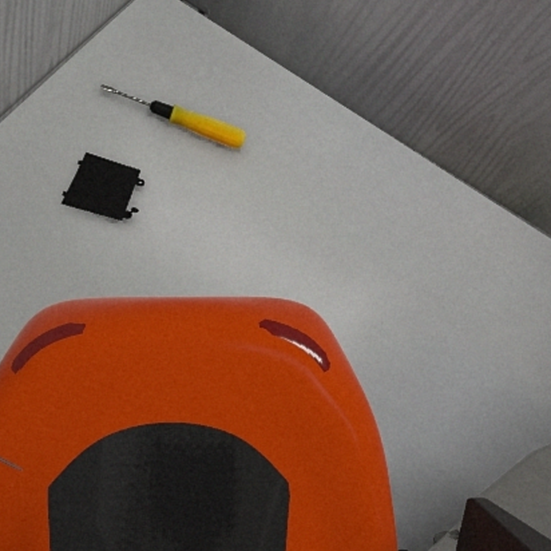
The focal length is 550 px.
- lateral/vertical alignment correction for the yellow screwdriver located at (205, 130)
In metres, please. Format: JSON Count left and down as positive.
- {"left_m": 0.012, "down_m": -0.012}
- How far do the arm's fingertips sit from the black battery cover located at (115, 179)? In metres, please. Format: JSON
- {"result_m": 0.376}
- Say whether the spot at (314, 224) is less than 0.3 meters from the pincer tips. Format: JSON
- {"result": false}
